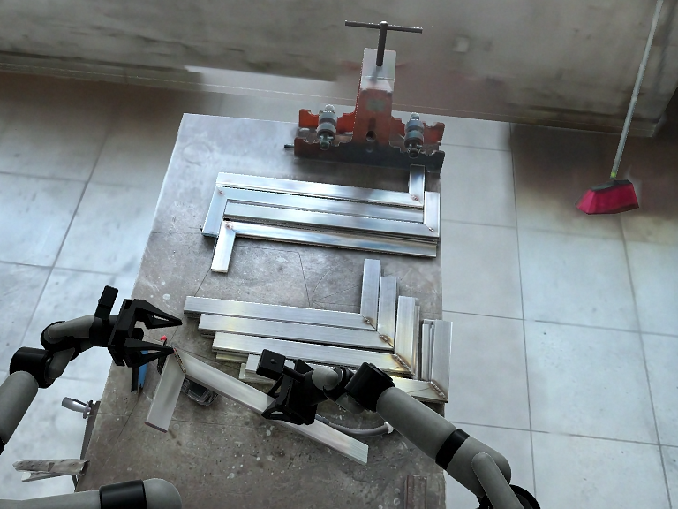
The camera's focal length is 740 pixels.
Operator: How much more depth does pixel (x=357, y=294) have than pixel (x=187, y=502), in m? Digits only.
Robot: 0.32
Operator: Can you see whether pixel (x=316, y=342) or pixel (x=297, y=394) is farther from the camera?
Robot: pixel (x=316, y=342)
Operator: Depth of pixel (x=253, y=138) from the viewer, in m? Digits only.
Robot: 2.06
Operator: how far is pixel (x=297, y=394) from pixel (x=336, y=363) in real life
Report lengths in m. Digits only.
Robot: 0.35
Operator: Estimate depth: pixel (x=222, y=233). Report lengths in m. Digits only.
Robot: 1.84
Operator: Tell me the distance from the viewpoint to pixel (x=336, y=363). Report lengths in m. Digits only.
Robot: 1.62
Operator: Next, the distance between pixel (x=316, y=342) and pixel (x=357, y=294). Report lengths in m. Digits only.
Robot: 0.18
